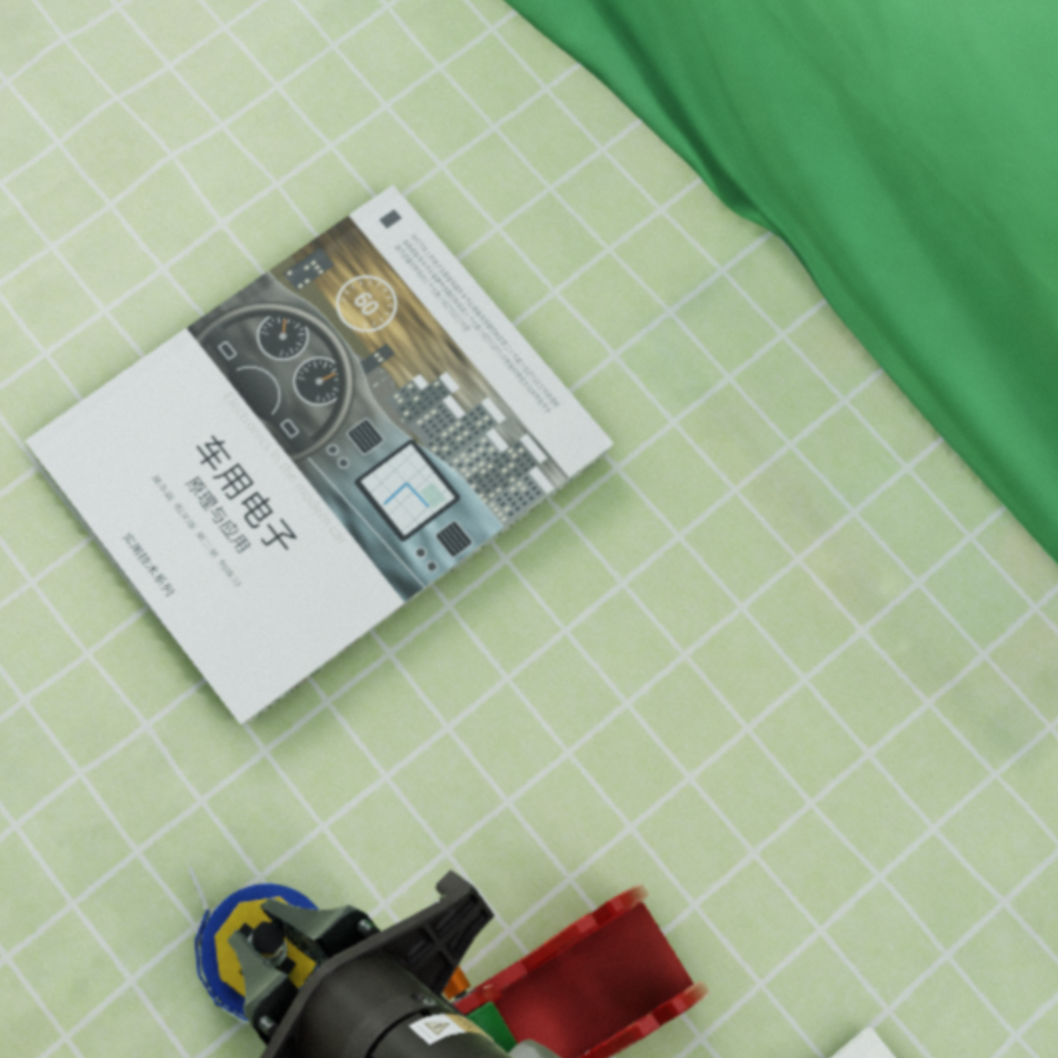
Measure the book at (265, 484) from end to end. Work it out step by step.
Actual span ≈ 23.8 cm
Edge pixels: (133, 584), (499, 310)
Span in the image = √((499 − 133)² + (584 − 310)²) = 457 px
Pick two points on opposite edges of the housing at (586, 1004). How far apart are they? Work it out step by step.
Actual span ≈ 5.7 cm
Edge pixels: (546, 941), (617, 1052)
Span in the image = √((617 − 546)² + (1052 − 941)²) = 132 px
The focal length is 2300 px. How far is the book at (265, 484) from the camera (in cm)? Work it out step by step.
Depth = focal length × actual span / span in the image = 2300 × 23.8 / 457 = 119.8 cm
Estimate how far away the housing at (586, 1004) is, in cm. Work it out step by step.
Depth = focal length × actual span / span in the image = 2300 × 5.7 / 132 = 99.3 cm
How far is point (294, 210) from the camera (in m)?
1.242
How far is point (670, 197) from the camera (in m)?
1.249
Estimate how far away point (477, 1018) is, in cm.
101.9
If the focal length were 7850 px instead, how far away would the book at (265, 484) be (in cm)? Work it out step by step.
Depth = focal length × actual span / span in the image = 7850 × 23.8 / 457 = 408.8 cm
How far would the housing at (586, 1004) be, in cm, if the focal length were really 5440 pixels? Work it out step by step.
Depth = focal length × actual span / span in the image = 5440 × 5.7 / 132 = 234.9 cm
